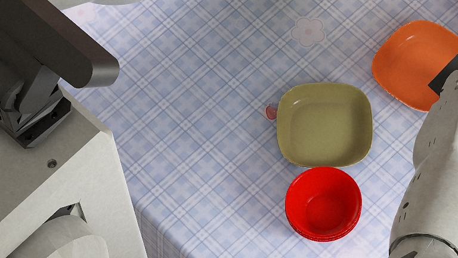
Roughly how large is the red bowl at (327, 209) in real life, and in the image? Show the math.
Real size ≈ 11.1 cm
Opposite edges: (285, 202), (361, 202)
Size in the image = 361 − 285 = 76 px
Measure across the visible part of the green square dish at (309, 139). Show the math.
Real size ≈ 14.6 cm
Opposite edges: (276, 125), (373, 125)
Size in the image = 373 − 276 = 97 px
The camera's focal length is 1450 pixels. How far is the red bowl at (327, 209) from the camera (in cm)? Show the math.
Distance from the camera = focal length × real size ÷ size in the image = 1450 × 11.1 ÷ 76 = 211.8 cm
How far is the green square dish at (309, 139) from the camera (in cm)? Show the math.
Distance from the camera = focal length × real size ÷ size in the image = 1450 × 14.6 ÷ 97 = 218.2 cm
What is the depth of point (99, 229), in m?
1.486
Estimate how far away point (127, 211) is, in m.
1.512
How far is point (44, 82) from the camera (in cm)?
132.4
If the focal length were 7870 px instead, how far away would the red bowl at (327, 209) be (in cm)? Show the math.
Distance from the camera = focal length × real size ÷ size in the image = 7870 × 11.1 ÷ 76 = 1149.4 cm
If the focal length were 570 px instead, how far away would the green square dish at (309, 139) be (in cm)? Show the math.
Distance from the camera = focal length × real size ÷ size in the image = 570 × 14.6 ÷ 97 = 85.8 cm
